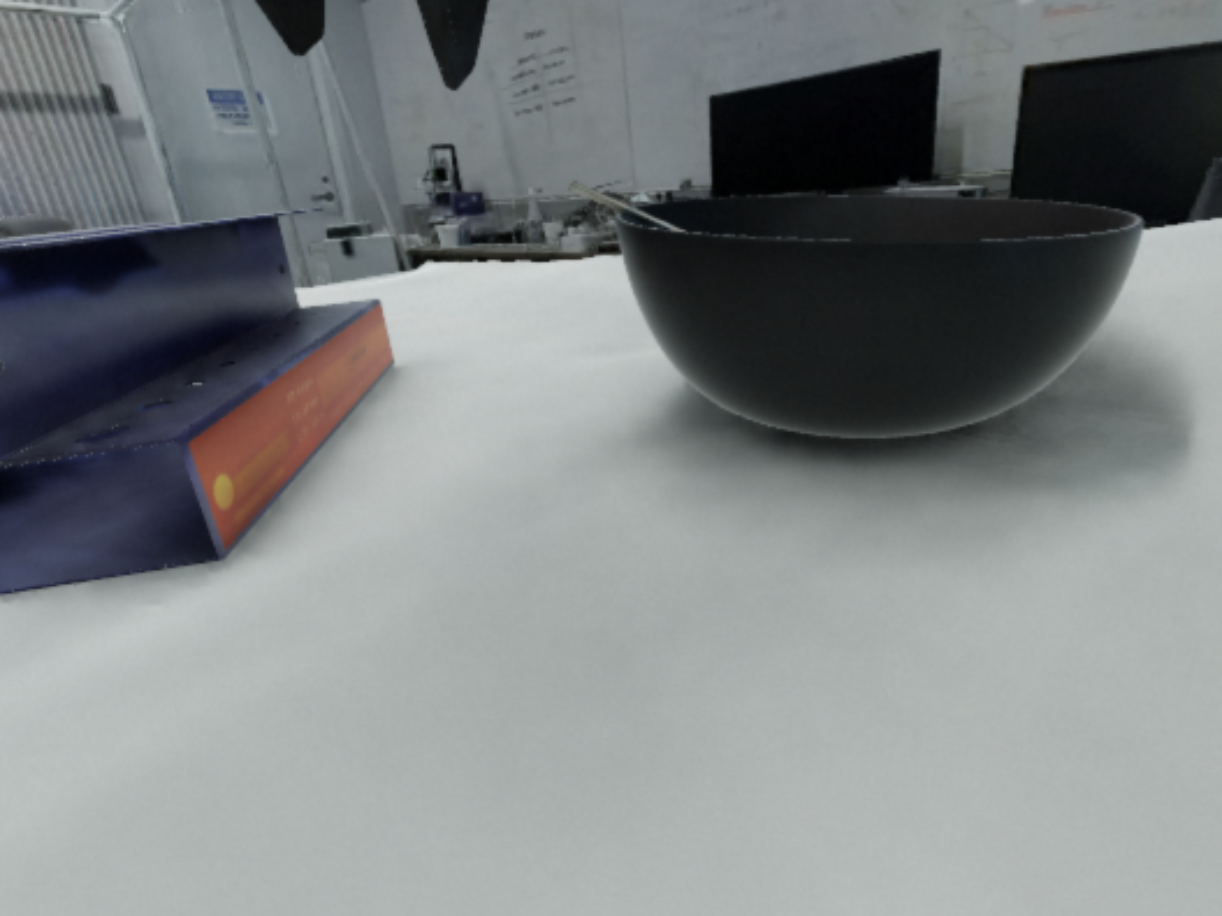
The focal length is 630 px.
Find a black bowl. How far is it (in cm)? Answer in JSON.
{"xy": [847, 307], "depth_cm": 15.5}
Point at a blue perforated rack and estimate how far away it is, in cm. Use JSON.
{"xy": [45, 353], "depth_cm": 16.1}
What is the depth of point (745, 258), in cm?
16.0
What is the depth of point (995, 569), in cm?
13.5
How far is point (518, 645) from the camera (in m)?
0.125
